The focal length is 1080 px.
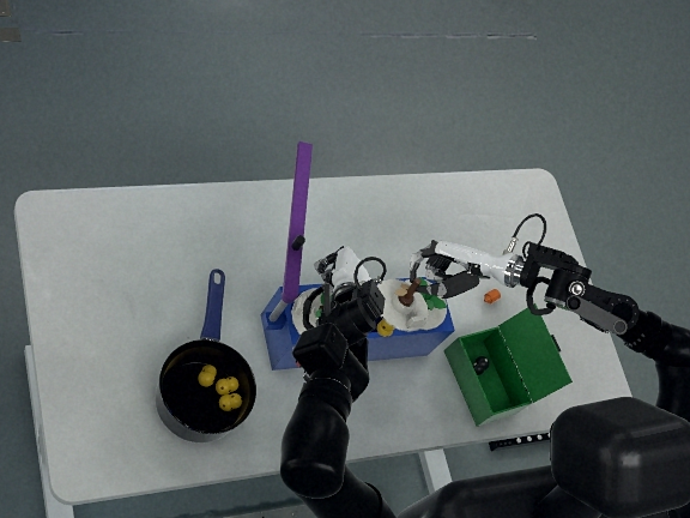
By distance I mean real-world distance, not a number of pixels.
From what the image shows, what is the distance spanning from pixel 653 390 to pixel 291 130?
51.97 inches

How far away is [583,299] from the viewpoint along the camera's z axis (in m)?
1.695

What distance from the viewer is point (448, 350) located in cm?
215.3

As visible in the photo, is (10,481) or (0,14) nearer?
(10,481)

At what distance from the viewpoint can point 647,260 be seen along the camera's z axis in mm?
3462

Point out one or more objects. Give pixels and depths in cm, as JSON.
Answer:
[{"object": "bin", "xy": [502, 401], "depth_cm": 215.9}, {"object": "pot", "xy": [180, 395], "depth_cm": 193.4}, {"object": "blue box", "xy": [286, 335], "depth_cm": 193.6}]

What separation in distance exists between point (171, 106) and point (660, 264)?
1.610 metres

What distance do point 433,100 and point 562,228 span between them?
114.4cm

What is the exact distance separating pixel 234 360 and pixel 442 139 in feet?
5.391

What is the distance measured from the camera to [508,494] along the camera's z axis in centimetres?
151.5

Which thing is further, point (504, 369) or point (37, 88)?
point (37, 88)

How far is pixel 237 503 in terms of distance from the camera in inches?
104.47

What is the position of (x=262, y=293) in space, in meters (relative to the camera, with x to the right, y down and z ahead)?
(-0.159, 0.066, 2.089)

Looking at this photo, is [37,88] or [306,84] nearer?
[37,88]

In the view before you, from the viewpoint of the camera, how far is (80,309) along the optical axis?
1.945 m

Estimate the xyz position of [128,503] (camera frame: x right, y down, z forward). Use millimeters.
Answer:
(-516, 582, 2561)

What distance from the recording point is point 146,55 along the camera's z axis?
10.351 feet

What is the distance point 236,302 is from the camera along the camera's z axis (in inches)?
81.10
